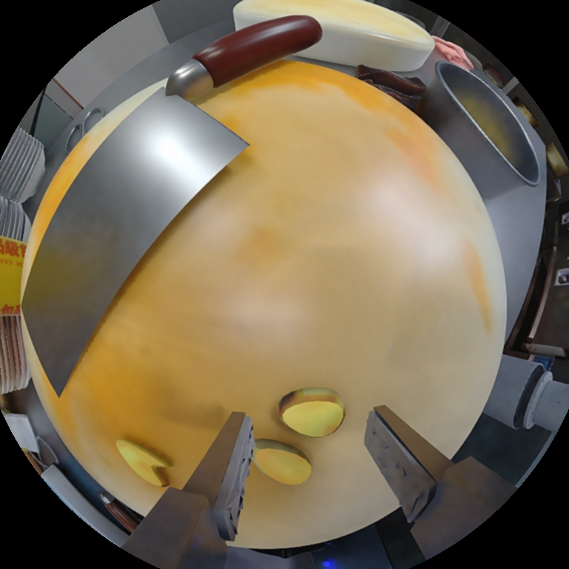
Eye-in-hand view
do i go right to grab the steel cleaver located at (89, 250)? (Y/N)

N

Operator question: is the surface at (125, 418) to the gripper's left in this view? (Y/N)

Y

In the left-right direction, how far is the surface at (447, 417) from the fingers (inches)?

right by 3.2 in

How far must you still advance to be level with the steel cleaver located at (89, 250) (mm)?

12 mm

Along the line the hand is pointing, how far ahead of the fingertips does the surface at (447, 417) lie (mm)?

19 mm

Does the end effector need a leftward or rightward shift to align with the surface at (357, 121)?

right

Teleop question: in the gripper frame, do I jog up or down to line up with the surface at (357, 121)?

up

